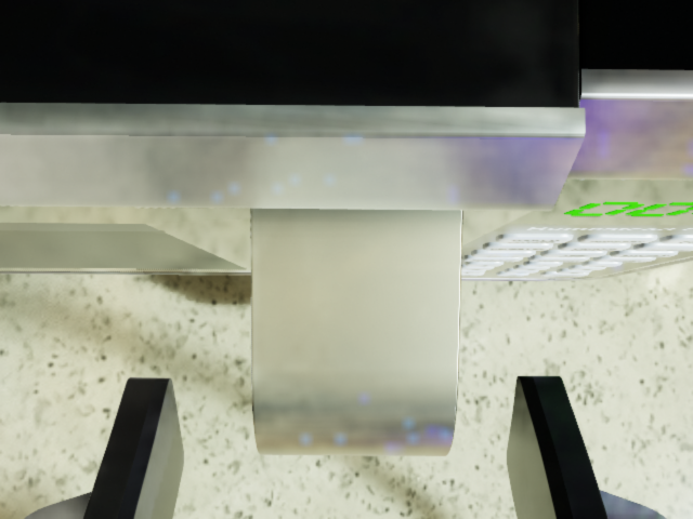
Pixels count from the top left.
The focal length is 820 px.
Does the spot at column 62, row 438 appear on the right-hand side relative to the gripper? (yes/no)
No
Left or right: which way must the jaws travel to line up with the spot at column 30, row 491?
Left
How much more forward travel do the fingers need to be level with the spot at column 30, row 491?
5.3 in
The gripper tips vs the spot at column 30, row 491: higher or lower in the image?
Higher
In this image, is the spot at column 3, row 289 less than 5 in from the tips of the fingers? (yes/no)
No
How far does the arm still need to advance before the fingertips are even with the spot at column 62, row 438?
5.9 in
